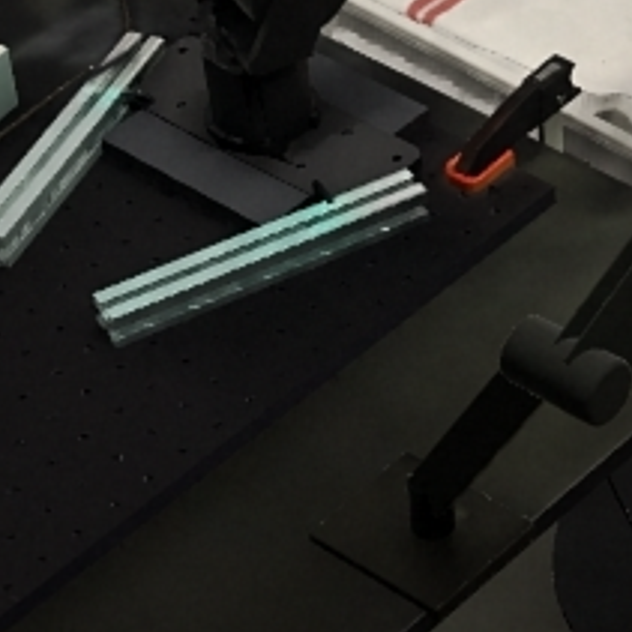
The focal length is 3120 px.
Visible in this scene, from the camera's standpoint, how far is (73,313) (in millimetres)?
1773

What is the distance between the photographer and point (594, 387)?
1414mm

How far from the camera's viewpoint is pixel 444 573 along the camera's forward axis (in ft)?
5.267

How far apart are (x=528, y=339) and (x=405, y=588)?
0.213m

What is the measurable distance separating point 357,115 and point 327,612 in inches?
14.95

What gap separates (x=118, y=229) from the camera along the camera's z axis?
182.6cm

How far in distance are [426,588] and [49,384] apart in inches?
10.34

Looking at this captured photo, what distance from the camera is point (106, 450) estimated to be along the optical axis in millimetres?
1686

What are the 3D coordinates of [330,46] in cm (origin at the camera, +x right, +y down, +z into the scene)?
(0.9, -17.0, 196.3)

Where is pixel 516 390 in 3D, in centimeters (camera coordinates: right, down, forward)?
(9.4, 3.5, 146.9)

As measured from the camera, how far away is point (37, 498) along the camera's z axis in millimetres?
1663

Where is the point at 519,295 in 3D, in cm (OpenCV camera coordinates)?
(11.5, -1.2, 176.9)

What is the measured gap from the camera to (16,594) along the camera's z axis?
5.289 feet

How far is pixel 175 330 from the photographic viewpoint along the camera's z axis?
69.03 inches

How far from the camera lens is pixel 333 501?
1.659 metres
